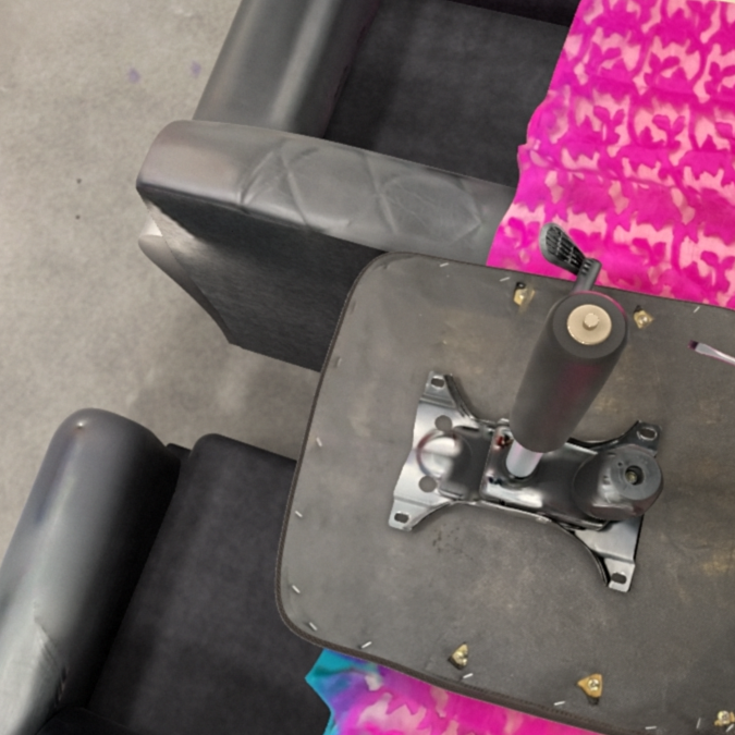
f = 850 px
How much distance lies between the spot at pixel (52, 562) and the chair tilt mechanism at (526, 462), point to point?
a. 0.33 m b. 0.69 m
b
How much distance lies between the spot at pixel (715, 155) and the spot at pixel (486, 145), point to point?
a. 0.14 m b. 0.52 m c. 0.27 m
b
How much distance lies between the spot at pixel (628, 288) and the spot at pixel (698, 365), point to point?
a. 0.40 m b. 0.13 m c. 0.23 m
b
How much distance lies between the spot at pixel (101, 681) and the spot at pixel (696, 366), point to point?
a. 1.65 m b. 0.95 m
b
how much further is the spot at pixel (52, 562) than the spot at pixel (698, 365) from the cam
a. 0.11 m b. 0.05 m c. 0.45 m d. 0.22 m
d
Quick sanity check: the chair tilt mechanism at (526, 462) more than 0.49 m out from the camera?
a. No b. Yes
b
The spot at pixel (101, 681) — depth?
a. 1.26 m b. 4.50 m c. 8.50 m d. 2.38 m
a
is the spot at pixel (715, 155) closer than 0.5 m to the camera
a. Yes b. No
b
